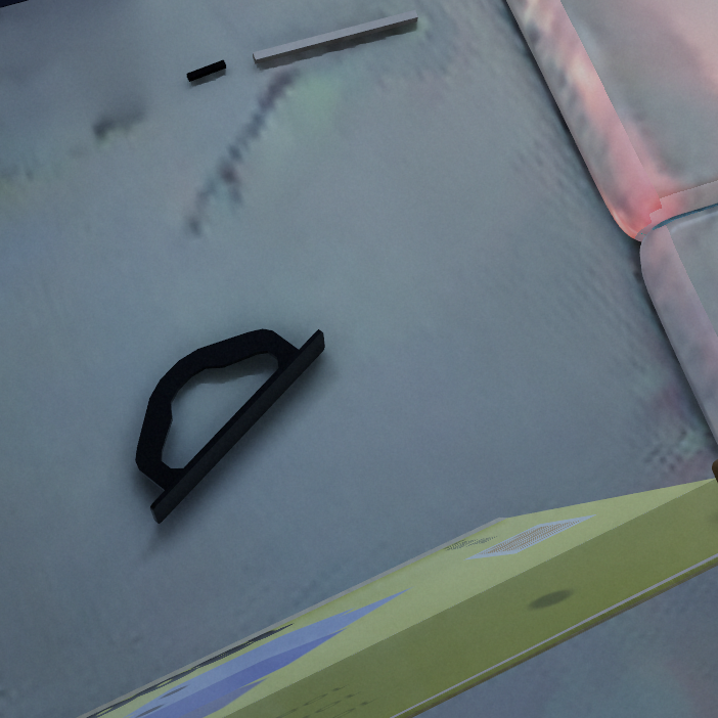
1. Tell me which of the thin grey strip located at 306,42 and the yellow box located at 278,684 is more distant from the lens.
thin grey strip
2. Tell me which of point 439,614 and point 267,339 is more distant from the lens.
point 267,339
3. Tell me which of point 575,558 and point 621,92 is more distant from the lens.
point 621,92
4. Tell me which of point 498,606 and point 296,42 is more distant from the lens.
point 296,42
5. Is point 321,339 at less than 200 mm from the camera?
No.
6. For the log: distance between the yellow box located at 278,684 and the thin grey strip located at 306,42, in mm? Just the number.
269
